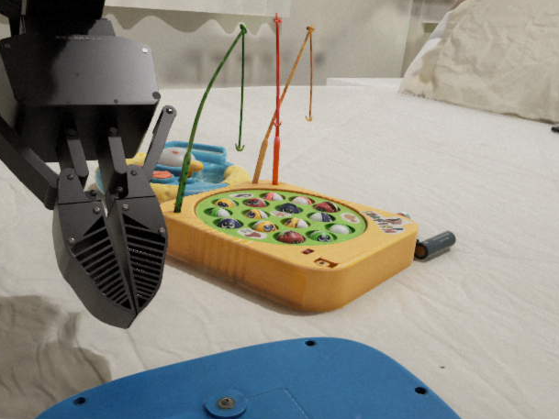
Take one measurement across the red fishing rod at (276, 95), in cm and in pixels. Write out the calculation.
Real span ≈ 14.9 cm
Edges: (276, 184), (277, 12)
Apparent span = √((277 − 276)² + (184 − 12)²) = 172 px
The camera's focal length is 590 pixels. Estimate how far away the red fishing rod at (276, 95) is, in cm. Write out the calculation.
Distance from the camera = focal length × real span / apparent span = 590 × 14.9 / 172 = 51.1 cm
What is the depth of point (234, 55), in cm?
199.7
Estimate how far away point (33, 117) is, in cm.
29.5
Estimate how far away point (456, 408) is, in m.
0.299
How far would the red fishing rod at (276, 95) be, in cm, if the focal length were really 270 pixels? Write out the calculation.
Distance from the camera = focal length × real span / apparent span = 270 × 14.9 / 172 = 23.4 cm
